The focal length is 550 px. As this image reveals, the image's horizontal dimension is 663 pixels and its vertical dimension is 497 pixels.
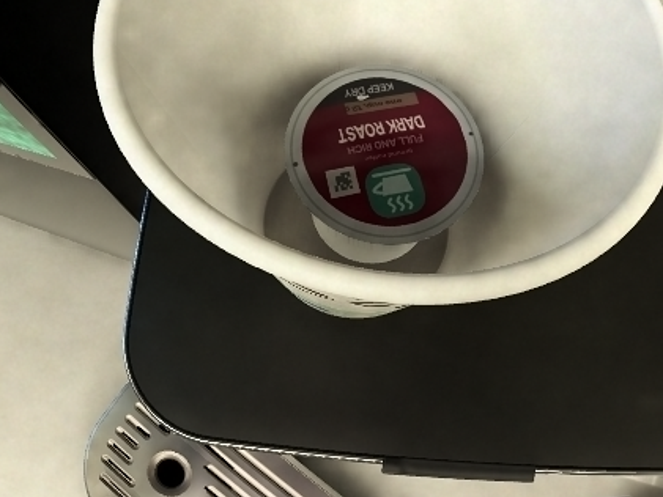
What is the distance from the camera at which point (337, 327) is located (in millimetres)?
173

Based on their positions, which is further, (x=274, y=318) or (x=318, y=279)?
(x=274, y=318)

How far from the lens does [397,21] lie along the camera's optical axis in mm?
130

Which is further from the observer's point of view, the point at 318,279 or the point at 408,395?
the point at 408,395

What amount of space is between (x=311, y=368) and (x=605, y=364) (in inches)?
3.97

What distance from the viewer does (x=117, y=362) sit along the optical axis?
0.379 metres

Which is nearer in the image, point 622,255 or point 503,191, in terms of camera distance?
point 503,191

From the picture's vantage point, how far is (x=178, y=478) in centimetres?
35.1

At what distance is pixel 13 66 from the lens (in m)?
0.130

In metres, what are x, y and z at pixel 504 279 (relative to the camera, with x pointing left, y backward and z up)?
(-0.020, -0.061, -0.003)

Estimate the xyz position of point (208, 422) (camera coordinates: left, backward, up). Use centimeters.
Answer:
(3.9, -16.5, -5.4)

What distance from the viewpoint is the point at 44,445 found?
14.21 inches

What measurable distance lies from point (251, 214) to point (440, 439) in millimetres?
90

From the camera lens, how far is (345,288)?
61mm

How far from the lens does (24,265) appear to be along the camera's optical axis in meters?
0.399

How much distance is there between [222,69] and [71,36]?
71mm

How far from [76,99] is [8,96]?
30mm
